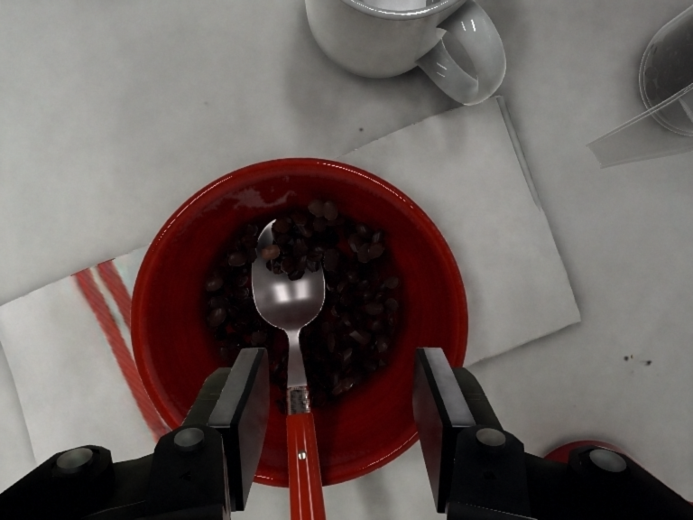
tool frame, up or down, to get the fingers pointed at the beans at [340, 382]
Down.
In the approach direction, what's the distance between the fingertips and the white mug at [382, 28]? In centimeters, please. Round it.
10 cm.
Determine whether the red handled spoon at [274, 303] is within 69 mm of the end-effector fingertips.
No.
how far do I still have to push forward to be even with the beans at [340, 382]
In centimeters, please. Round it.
13 cm.
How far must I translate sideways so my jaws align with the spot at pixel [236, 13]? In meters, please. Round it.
Left: 0.06 m.
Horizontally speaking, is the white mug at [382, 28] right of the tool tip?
Yes.
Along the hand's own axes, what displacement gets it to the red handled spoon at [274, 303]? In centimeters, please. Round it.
Left: 4 cm / down: 3 cm / forward: 15 cm.
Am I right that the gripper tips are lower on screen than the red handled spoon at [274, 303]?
Yes.
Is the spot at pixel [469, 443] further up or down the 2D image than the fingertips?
Down.
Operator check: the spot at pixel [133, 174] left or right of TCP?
Left.
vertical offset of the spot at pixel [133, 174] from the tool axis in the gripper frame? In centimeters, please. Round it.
Up: 4 cm.
